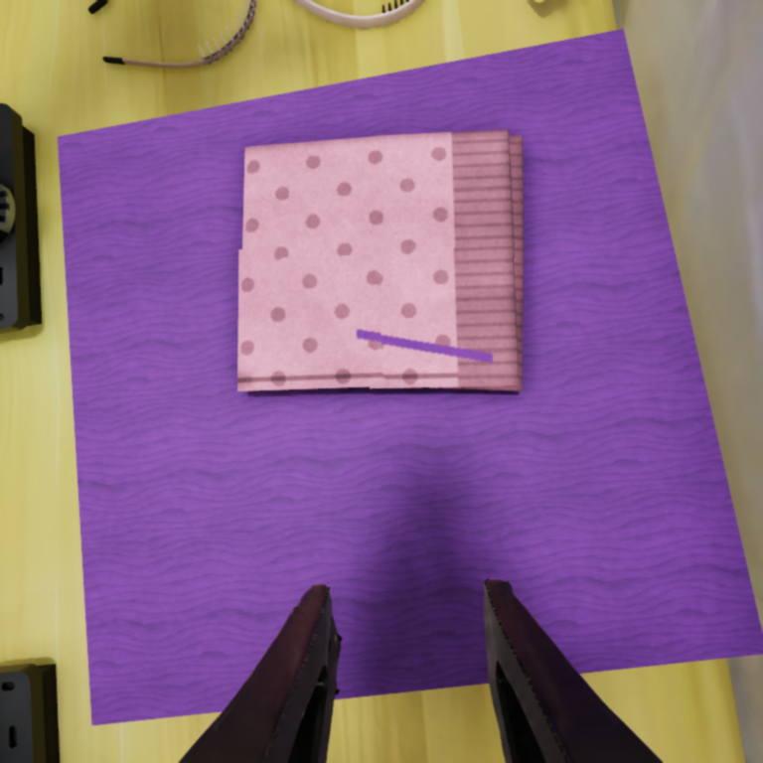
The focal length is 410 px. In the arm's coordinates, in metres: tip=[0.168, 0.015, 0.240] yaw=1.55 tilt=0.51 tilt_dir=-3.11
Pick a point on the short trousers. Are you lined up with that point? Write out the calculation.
Short trousers: at (433, 281)
Going straight down, the gripper lands at: (409, 493)
Error right in the picture: about 0.020 m
Error up in the picture: about 0.115 m
Picture right, in the arm's axes = (cos(yaw), sin(yaw)) = (cos(1.55), sin(1.55)) = (0.021, 1.000)
Picture up, in the arm's axes = (-sin(yaw), cos(yaw)) = (-1.000, 0.021)
Move = error right * picture right + error up * picture up = 0.020 * (0.021, 1.000) + 0.115 * (-1.000, 0.021) = (-0.115, 0.022) m
Target = tip + move = (0.168, 0.015) + (-0.115, 0.022) = (0.053, 0.037) m
Length of the move = sqrt((-0.115)^2 + 0.022^2) = 0.117 m
Lined up (within 0.02 m)? 0.117 >= 0.02, so no
